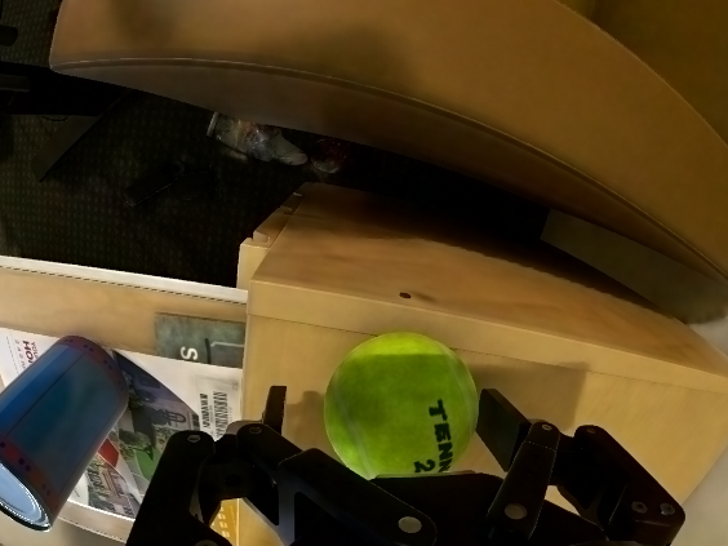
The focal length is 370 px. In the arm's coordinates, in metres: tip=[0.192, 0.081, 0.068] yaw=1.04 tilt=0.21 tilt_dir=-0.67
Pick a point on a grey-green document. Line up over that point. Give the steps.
Grey-green document: pixel (225, 345)
Spot straight below the gripper: (378, 373)
Gap right in the picture ≈ -0.087 m
Gap up in the picture ≈ -0.007 m (measured parallel to the ground, though from here the point appears above the landing spot)
Picture right, in the arm's axes = (cos(yaw), sin(yaw)) = (cos(1.04), sin(1.04)) = (0.506, 0.862)
Picture up, in the arm's axes = (-sin(yaw), cos(yaw)) = (-0.862, 0.506)
Move = gap right × picture right + gap up × picture up = -0.087 × (0.506, 0.862) + (-0.007) × (-0.862, 0.506) = (-0.038, -0.079) m
Goal = tip + move = (0.192, 0.081) + (-0.038, -0.079) = (0.154, 0.002) m
Length of the move = √((-0.038)² + (-0.079)²) = 0.088 m
Lined up to begin with (within 0.02 m)? 0.088 ≥ 0.02, so no
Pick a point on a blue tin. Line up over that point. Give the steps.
Blue tin: pixel (61, 389)
Spot straight below the gripper: (378, 373)
Gap right in the picture ≈ -0.179 m
Gap up in the picture ≈ -0.016 m
Picture right, in the arm's axes = (cos(yaw), sin(yaw)) = (cos(1.04), sin(1.04)) = (0.506, 0.862)
Picture up, in the arm's axes = (-sin(yaw), cos(yaw)) = (-0.862, 0.506)
Move = gap right × picture right + gap up × picture up = -0.179 × (0.506, 0.862) + (-0.016) × (-0.862, 0.506) = (-0.077, -0.162) m
Goal = tip + move = (0.192, 0.081) + (-0.077, -0.162) = (0.115, -0.081) m
Length of the move = √((-0.077)² + (-0.162)²) = 0.179 m
Lined up to begin with (within 0.02 m)? 0.179 ≥ 0.02, so no
